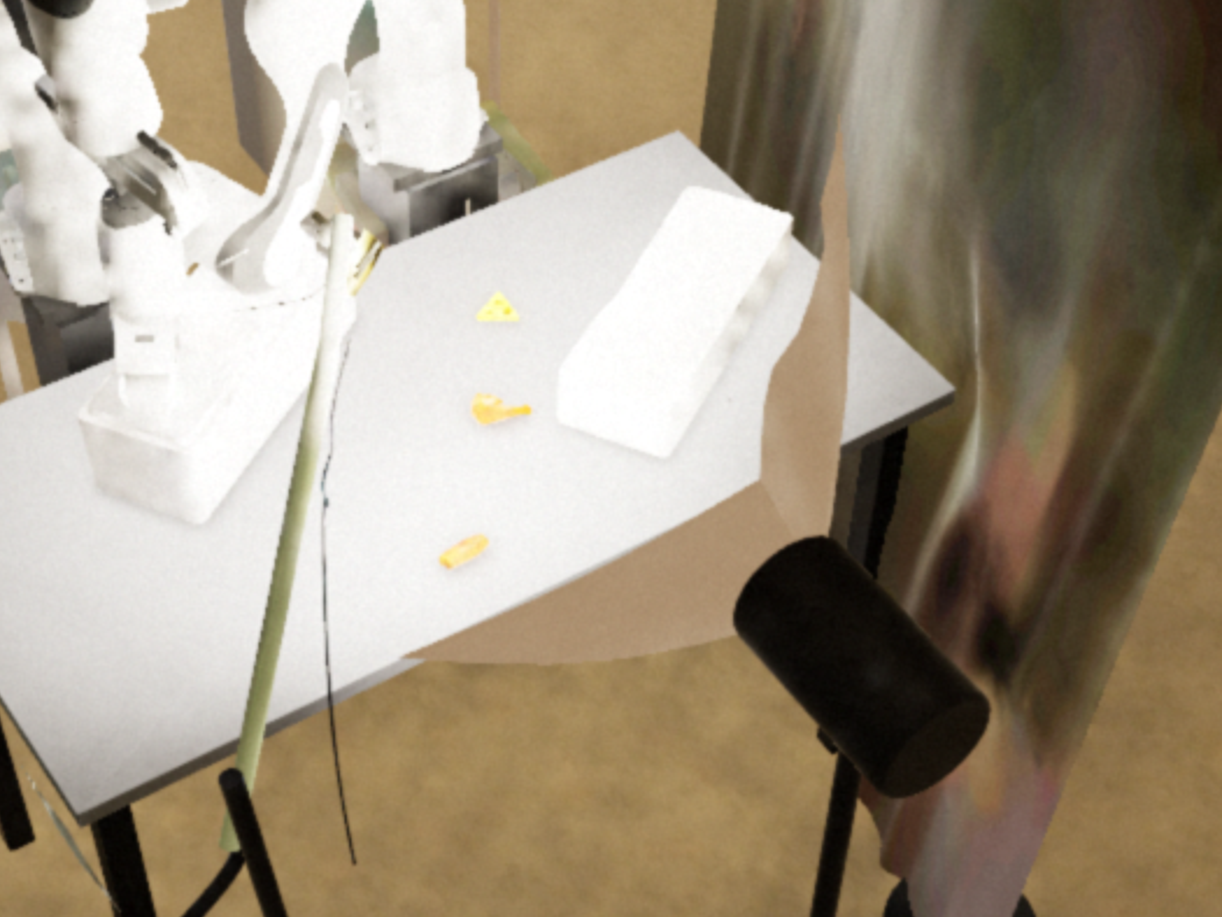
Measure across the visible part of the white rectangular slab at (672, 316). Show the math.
True size: about 15.7 cm
Endpoints: (623, 286), (731, 353)
Size in the image = sqrt((731 - 623)^2 + (353 - 286)^2) = 127 px
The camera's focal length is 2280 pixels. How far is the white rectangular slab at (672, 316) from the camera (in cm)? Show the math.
Depth = focal length * true size / size in the image = 2280 * 15.7 / 127 = 281.9 cm
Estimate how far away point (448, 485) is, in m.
2.70
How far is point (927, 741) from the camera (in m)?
1.92
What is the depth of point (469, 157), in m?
3.06
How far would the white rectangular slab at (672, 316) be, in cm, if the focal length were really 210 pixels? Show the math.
Depth = focal length * true size / size in the image = 210 * 15.7 / 127 = 26.0 cm
